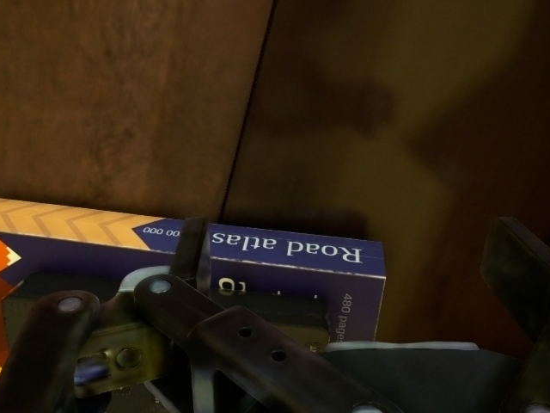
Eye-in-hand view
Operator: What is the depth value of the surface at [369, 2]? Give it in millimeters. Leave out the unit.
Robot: 213
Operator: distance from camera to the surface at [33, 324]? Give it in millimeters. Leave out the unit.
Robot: 100
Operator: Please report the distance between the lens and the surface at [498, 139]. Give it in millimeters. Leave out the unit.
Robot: 239
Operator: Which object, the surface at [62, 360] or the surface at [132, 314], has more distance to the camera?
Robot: surface at [132, 314]
